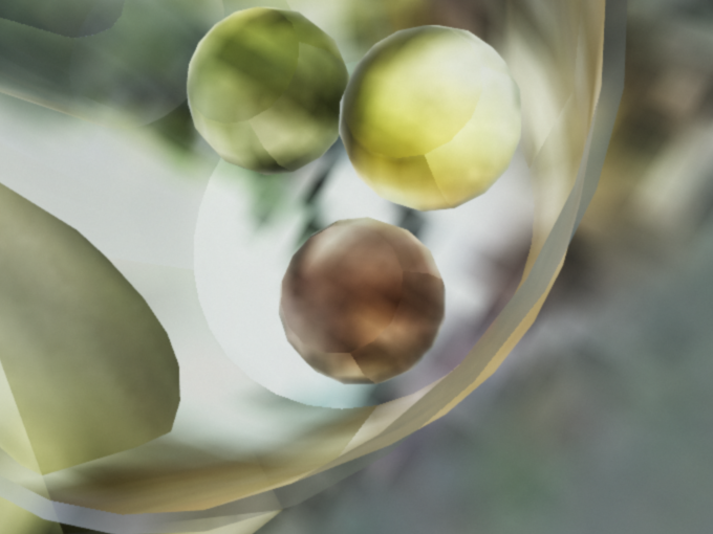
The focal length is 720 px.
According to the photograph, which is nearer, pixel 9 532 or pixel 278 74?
pixel 9 532

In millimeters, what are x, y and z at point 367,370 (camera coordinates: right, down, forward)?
(2, 20, 142)

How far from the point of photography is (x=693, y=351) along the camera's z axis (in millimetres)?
146

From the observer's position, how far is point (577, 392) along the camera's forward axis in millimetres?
153

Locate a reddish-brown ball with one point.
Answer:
[381,317]

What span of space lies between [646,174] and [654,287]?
26 millimetres

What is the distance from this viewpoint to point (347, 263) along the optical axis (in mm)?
138

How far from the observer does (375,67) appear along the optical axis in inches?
5.62

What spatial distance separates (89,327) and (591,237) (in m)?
0.110

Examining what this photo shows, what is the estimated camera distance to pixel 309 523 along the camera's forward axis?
167 millimetres

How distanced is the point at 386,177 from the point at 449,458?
6.3cm

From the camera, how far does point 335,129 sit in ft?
0.554

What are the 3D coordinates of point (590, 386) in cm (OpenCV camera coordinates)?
(4.9, 2.5, 15.2)

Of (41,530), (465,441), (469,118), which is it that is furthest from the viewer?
(465,441)

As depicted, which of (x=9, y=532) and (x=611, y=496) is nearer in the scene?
(x=9, y=532)

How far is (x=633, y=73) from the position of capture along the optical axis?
0.544 ft

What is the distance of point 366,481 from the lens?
0.165m

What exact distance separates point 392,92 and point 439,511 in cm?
9.0
